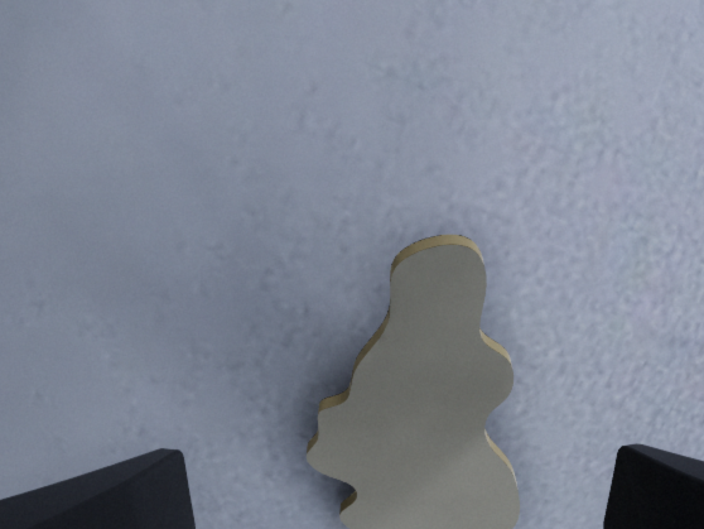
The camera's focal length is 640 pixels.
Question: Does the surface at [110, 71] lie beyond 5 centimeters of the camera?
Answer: yes

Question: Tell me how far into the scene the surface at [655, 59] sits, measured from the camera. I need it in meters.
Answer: ~0.112 meters

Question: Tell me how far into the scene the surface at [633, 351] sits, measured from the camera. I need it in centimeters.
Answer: ~12.7 centimeters

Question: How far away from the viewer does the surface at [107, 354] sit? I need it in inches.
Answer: ~4.6 inches

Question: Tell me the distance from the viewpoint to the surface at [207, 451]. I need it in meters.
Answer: ~0.123 meters

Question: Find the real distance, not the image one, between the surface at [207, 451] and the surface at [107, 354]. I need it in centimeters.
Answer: ~2.7 centimeters

